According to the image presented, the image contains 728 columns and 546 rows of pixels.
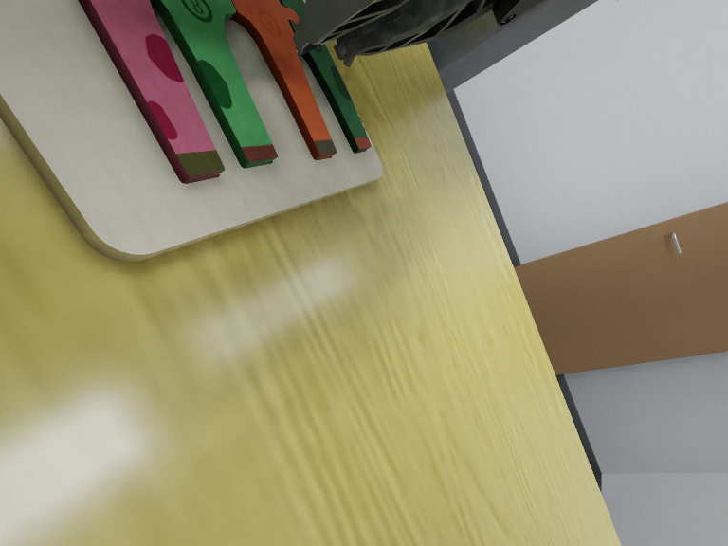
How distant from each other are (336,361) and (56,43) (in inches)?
4.42

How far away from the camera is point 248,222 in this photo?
12.2cm

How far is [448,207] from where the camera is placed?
0.259 m

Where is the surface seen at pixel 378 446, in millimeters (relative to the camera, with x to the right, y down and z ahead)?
(6, 65, 142)

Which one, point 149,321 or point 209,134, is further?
point 209,134

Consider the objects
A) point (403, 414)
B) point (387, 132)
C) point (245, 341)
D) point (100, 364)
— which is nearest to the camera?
point (100, 364)

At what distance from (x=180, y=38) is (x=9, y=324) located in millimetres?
89

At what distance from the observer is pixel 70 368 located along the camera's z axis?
8.4cm

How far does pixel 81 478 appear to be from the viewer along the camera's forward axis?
0.080 meters

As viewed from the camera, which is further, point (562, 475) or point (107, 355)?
point (562, 475)

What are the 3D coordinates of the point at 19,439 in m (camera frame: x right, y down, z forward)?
(-0.061, 0.030, 0.075)

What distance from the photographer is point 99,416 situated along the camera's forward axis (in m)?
0.084

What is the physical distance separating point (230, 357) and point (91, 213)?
0.155 feet

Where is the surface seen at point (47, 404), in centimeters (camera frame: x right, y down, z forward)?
(-6.0, 2.5, 7.9)

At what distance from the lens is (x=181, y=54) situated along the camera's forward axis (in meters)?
0.120

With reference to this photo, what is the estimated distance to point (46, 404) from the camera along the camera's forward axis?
79 mm

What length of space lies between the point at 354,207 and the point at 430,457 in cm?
11.6

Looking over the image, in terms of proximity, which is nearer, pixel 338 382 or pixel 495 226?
pixel 338 382

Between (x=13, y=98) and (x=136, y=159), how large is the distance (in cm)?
2.3

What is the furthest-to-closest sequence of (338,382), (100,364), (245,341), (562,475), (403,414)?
(562,475)
(403,414)
(338,382)
(245,341)
(100,364)

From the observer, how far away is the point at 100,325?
0.089 metres

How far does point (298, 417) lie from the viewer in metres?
0.120

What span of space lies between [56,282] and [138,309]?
16mm
